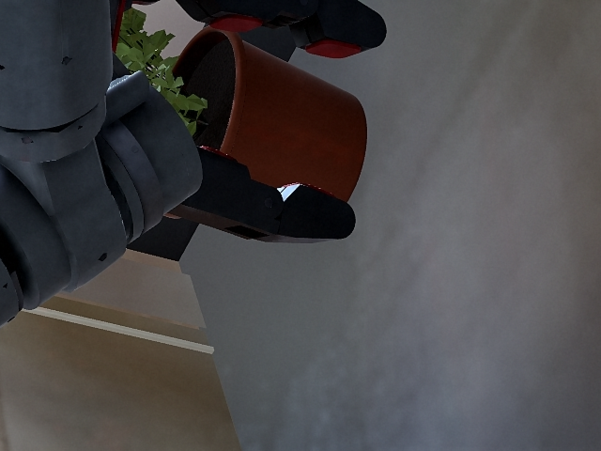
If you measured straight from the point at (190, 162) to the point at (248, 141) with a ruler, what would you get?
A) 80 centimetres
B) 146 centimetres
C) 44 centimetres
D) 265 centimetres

B

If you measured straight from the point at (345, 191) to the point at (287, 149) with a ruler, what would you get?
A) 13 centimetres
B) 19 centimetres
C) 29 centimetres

A

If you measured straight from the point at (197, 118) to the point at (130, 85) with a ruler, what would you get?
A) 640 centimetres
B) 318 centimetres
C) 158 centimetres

C

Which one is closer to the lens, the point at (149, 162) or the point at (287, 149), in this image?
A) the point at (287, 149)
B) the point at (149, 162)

B

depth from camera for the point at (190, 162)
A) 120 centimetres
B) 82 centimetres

B

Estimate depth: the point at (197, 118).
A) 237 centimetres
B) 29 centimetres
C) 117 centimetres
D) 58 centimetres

A

